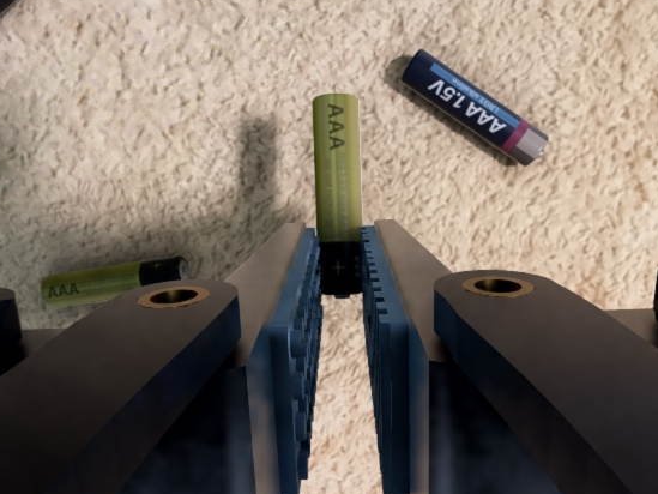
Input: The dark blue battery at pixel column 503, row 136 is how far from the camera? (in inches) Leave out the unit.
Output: 5.4
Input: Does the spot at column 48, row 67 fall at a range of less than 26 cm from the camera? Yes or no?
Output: yes
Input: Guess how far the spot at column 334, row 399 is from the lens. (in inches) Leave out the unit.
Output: 6.4
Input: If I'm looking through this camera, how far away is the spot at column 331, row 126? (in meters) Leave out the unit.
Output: 0.108
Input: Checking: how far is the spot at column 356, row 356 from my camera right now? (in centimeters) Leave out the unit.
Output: 16.0
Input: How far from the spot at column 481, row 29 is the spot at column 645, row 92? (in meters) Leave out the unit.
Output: 0.050
